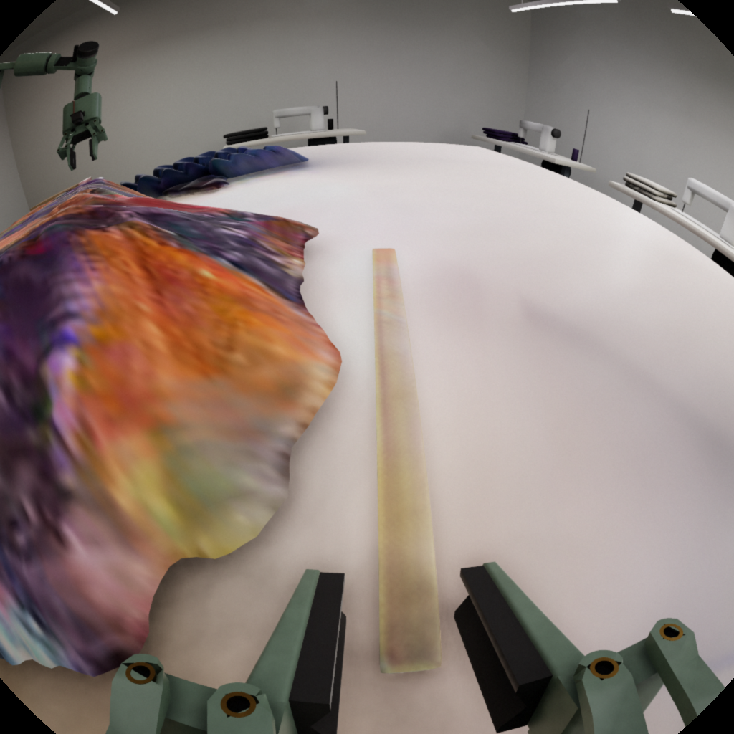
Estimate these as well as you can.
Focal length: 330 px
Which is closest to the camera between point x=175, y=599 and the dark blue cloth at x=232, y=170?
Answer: Point x=175, y=599.
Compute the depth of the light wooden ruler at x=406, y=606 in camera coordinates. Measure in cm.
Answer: 9.3 centimetres.
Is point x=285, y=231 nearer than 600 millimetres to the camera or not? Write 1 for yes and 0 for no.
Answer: 1
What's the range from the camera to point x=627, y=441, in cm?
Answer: 13.9 centimetres.
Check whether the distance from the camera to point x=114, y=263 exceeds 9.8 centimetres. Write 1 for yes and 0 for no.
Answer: 1
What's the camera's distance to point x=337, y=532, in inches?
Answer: 4.6 inches.
